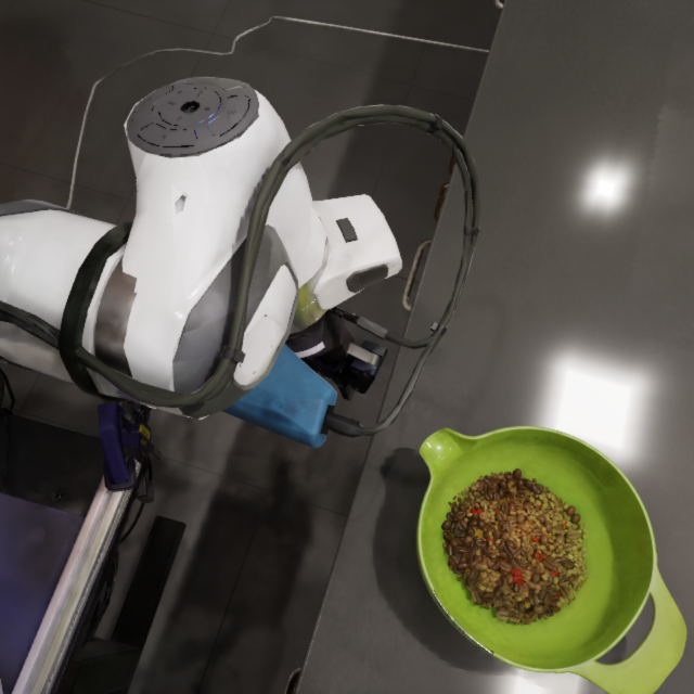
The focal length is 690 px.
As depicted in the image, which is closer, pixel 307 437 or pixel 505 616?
pixel 307 437

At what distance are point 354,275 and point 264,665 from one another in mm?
1192

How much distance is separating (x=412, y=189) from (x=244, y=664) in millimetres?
1222

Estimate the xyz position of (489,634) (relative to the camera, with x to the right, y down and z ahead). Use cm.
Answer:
(11.8, 23.8, 57.3)

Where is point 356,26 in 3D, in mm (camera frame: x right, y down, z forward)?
(28, -957, 2070)

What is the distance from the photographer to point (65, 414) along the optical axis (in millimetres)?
1606

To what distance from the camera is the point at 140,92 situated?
1960 mm

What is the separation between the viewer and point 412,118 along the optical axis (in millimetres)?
406

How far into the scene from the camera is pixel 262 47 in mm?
2032

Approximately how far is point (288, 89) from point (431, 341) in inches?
66.33

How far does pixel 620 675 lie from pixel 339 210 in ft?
1.31

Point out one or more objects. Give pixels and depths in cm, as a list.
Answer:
- handle [406,294]: 82.5 cm
- beans [484,582]: 59.3 cm
- lime green mixing bowl [614,614]: 56.1 cm
- brown granules [539,606]: 58.5 cm

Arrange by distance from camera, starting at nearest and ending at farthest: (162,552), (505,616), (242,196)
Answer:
1. (242,196)
2. (505,616)
3. (162,552)

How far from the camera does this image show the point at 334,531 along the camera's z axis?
1521mm

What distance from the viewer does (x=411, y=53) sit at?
2.04 m

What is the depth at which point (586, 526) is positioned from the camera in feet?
2.02

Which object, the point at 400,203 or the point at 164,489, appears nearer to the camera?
the point at 164,489

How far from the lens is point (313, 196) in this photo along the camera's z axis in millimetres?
1843
